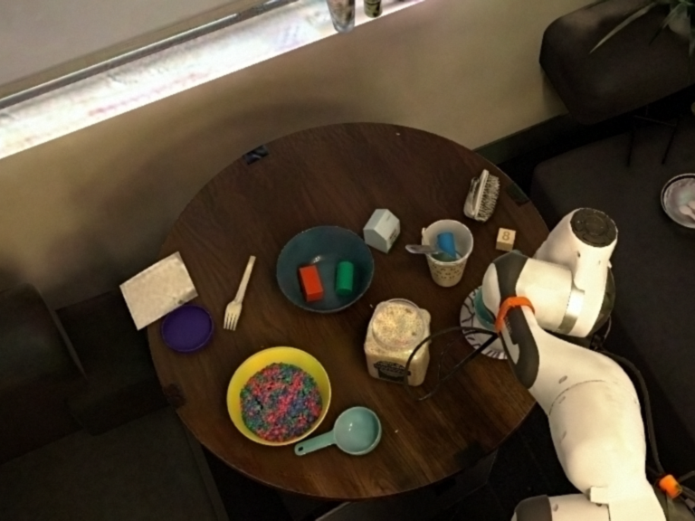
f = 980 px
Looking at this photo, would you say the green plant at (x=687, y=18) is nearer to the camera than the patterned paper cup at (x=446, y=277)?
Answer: No.
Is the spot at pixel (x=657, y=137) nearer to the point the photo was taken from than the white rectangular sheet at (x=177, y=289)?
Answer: No.
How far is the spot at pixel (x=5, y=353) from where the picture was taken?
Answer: 7.2 feet.
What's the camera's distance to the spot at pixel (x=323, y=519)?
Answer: 6.7 feet.
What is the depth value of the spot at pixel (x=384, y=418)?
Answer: 5.5 feet.
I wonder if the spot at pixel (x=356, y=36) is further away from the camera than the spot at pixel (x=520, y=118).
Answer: No.
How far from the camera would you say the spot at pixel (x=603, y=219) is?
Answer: 4.5 feet.
